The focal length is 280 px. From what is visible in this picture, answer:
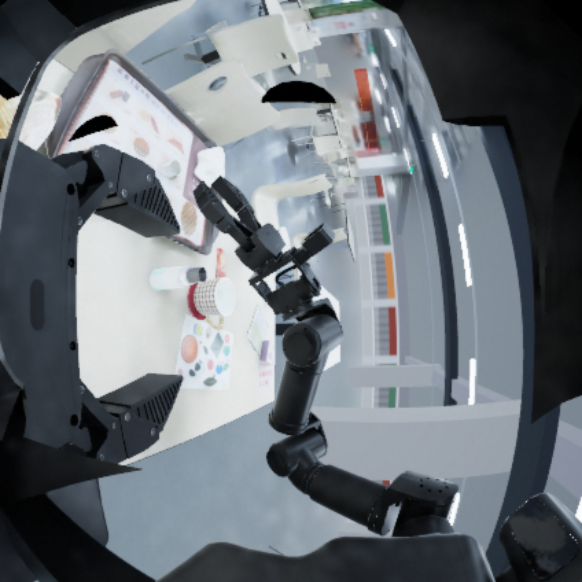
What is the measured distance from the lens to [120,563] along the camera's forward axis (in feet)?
0.902

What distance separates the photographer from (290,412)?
50.2 cm

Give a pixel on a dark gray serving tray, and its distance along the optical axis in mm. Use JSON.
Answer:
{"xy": [83, 84], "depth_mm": 253}

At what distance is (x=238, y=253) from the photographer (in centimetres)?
47.7

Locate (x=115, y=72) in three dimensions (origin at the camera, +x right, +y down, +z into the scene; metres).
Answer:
(-0.290, -0.388, 0.321)

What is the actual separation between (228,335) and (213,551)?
1.652ft

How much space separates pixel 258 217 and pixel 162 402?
168.9 cm

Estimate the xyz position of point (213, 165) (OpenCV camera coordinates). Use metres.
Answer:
(-0.170, -0.285, 0.581)

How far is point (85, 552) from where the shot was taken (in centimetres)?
26.6

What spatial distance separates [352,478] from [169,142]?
728mm

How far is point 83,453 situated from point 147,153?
0.493 m

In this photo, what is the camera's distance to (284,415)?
507 mm

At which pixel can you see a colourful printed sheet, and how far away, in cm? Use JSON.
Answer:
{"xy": [205, 356], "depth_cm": 58.4}

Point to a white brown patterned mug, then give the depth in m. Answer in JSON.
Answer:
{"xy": [210, 291], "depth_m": 0.532}

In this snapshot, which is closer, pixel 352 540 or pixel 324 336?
pixel 352 540

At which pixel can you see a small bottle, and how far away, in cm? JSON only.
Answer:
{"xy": [195, 276], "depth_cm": 41.7}

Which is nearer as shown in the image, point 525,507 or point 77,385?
point 77,385

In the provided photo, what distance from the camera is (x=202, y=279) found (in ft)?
1.430

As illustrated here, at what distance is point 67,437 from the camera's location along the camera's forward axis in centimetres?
5.5

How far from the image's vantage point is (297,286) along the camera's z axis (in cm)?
49.7

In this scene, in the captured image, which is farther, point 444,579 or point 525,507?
point 525,507
